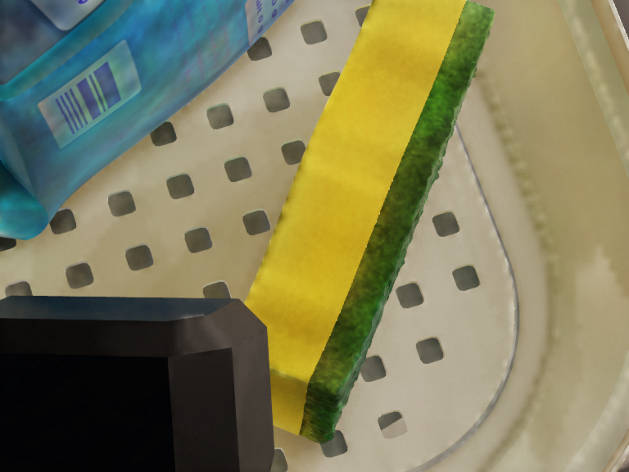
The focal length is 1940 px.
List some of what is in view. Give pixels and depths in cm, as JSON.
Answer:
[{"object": "yellow sponge", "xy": [355, 145], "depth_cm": 45.1}]

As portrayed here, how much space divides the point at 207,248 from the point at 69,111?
6.8 centimetres

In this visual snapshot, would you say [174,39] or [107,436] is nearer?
[107,436]

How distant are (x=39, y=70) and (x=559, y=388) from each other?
6.34 inches

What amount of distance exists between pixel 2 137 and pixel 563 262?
156 millimetres

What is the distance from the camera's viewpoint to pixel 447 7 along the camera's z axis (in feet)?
1.535

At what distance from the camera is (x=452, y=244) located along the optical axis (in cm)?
52.4

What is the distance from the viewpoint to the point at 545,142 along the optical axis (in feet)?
1.718

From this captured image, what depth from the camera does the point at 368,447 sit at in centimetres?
50.7

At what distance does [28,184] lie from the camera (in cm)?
49.0

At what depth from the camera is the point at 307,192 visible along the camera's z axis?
17.68 inches

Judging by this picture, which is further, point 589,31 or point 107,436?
point 589,31

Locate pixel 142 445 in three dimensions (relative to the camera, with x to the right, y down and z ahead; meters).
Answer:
(-0.032, 0.039, 0.362)

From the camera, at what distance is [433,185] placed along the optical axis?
0.528 metres

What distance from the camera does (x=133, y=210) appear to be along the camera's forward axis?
52.4 cm

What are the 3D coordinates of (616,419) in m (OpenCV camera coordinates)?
(0.074, 0.045, 0.475)

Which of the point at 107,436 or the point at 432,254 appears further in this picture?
the point at 432,254
